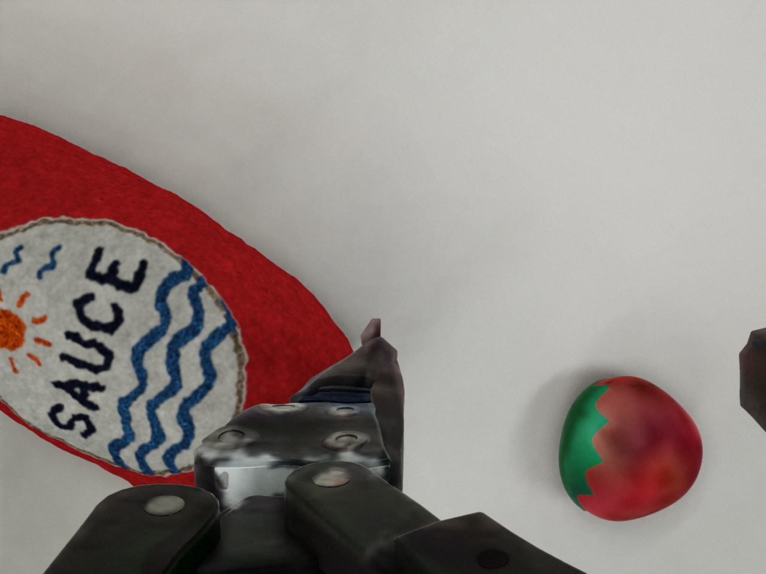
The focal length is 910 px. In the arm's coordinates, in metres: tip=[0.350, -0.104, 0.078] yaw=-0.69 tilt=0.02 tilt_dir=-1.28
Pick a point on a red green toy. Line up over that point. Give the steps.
Red green toy: at (651, 457)
Where the gripper would land: (500, 249)
Offset right in the picture ≈ 0.040 m
Offset up in the picture ≈ -0.056 m
Picture right, in the arm's axes = (cos(yaw), sin(yaw)) = (cos(-0.69), sin(-0.69)) = (0.771, -0.637)
Picture up, in the arm's axes = (-sin(yaw), cos(yaw)) = (0.637, 0.771)
Move = offset right × picture right + offset up × picture up = 0.040 × (0.771, -0.637) + (-0.056) × (0.637, 0.771) = (-0.005, -0.069) m
Target = tip + move = (0.350, -0.104) + (-0.005, -0.069) = (0.345, -0.173) m
Distance to move = √((-0.005)² + (-0.069)²) = 0.069 m
Lined up before moving (within 0.02 m)? 0.069 ≥ 0.02, so no
